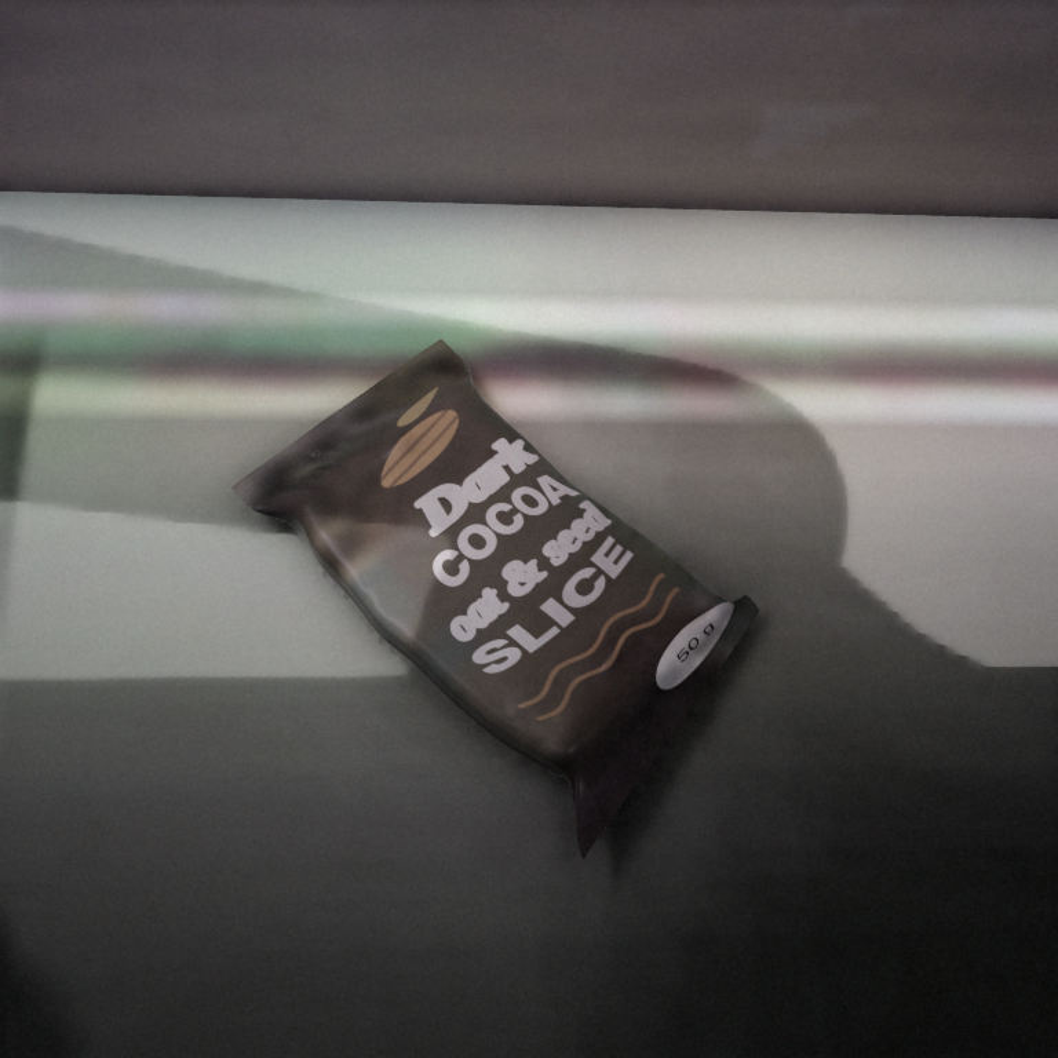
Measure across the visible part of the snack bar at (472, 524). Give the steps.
Actual size: about 12.2 cm
Opposite edges: (353, 399), (673, 735)
Size in pixels = sqrt((673 - 353)^2 + (735 - 399)^2) = 464 px
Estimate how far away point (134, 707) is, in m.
0.23
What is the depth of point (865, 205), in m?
0.32
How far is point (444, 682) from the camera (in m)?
0.22
